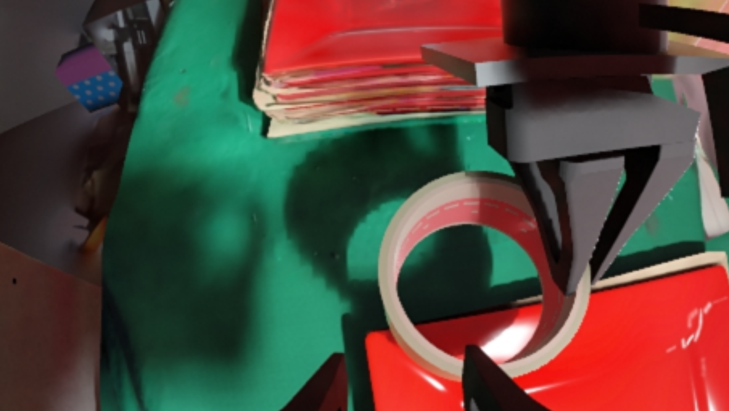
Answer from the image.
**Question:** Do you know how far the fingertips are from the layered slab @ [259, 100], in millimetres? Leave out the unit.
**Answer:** 223

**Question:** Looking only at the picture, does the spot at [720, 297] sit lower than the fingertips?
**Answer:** nope

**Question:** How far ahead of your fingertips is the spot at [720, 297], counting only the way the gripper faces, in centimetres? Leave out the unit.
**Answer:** 10.4

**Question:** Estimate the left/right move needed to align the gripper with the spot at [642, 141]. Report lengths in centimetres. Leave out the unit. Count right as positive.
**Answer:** +7.2

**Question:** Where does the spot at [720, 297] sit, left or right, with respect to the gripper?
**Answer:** right

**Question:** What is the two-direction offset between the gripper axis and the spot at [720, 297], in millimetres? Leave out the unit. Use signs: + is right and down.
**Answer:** +220, +59

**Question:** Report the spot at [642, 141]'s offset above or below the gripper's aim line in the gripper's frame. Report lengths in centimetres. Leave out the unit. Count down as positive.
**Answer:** -5.8

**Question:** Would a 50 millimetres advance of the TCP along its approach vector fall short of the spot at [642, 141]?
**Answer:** nope

